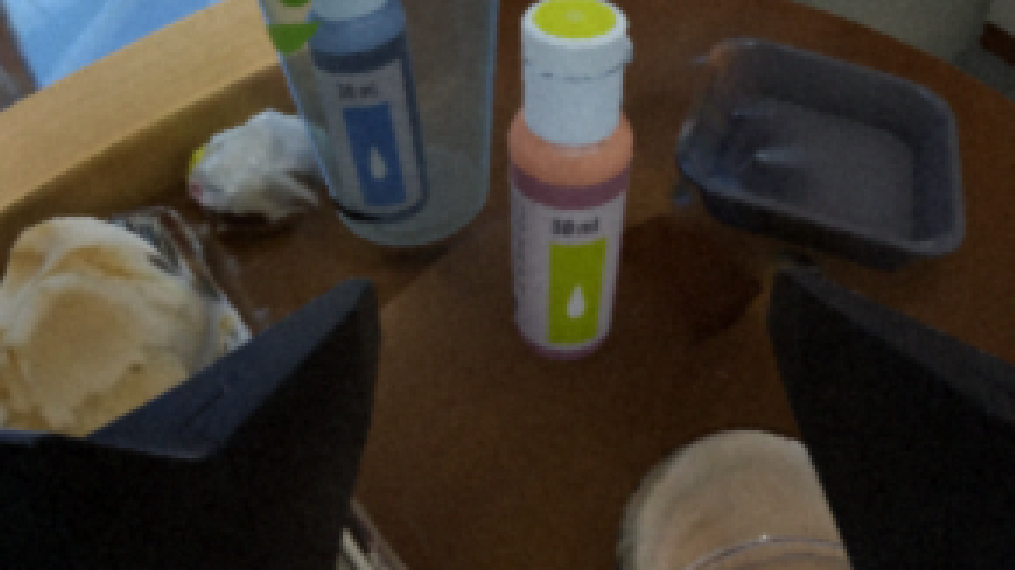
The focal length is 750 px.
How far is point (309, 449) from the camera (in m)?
0.080
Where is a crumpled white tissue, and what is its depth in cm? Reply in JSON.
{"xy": [225, 173], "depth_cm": 23.9}
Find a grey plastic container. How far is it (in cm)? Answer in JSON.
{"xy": [897, 162], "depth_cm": 26.8}
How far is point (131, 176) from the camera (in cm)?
26.2
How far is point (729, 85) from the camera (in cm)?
28.8
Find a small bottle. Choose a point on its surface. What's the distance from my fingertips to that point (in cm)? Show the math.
Where the fingertips would meet: pixel (578, 306), depth: about 11.1 cm
Small bottle: pixel (575, 194), depth: about 16.6 cm
Forward = object depth - fingertip depth = 16.6 - 11.1 = 5.5 cm
Right of the fingertips: about 0.5 cm
Down from the fingertips: about -2.4 cm
Straight-line distance = sqrt(forward^2 + right^2 + down^2) = sqrt(5.5^2 + 0.5^2 + (-2.4)^2) = 6.0 cm
